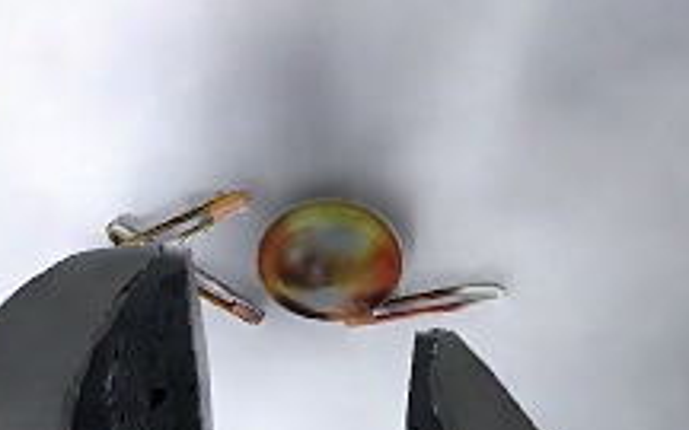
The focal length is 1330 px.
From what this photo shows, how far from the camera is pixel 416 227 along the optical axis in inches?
7.08

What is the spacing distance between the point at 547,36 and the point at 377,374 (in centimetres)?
6.1

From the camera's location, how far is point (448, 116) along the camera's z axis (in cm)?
16.9

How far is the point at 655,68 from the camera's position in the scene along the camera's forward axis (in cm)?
16.4

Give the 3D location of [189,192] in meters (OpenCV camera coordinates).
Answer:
(-0.020, -0.003, 0.177)

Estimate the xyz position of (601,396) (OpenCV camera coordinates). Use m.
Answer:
(0.038, 0.027, 0.199)

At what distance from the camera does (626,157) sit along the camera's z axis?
6.78 inches

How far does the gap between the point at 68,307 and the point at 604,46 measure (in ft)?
0.26

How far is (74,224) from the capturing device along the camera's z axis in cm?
18.0

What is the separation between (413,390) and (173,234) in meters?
0.06

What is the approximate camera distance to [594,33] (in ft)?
0.53

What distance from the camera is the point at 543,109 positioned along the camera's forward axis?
168 mm

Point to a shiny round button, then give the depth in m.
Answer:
[336,281], 0.175 m

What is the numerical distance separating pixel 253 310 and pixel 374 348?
19mm

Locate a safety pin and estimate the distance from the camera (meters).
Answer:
(218, 215), 0.175 meters

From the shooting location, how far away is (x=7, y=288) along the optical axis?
18.7 centimetres
